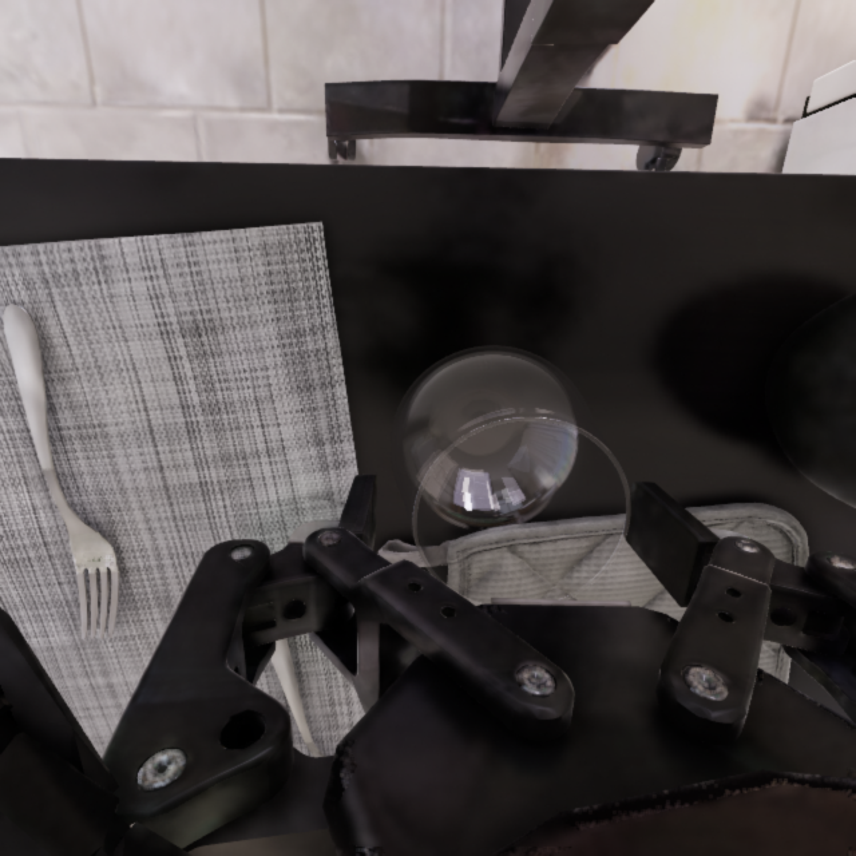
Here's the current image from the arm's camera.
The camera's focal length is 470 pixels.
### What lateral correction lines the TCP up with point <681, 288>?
Best guess: 10.3 cm right.

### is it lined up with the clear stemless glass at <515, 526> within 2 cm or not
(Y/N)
N

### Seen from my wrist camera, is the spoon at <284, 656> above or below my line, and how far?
That's 14.5 cm down, gripper frame.

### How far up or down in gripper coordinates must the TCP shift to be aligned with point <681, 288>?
Shift 6.7 cm up.

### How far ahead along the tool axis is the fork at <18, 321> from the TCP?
The fork at <18, 321> is 8.0 cm ahead.

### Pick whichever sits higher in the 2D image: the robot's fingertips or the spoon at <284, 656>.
The robot's fingertips are higher in the 2D image.

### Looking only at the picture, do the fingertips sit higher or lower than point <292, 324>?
The fingertips are lower in the picture.

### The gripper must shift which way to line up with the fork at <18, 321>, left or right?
Left for the fork at <18, 321>.

